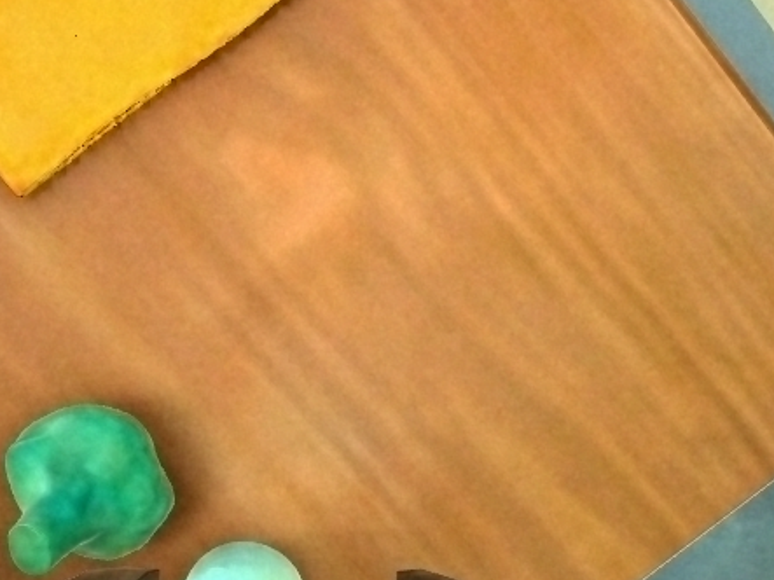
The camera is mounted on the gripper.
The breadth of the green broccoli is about 4.2 centimetres.
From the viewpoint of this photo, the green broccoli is 24.8 centimetres away.
